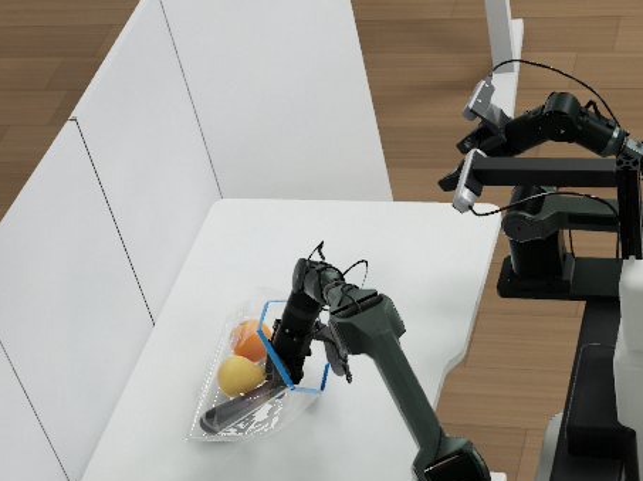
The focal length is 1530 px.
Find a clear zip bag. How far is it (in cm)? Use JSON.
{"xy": [271, 396], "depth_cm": 251.4}
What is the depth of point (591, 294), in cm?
262.7
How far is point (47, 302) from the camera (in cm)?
248.9
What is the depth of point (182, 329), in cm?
283.4
